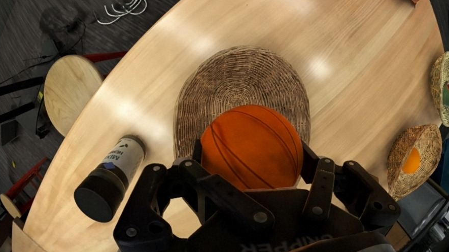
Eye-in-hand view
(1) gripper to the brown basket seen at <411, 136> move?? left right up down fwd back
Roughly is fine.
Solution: 33 centimetres to the right, 2 centimetres down, 4 centimetres forward
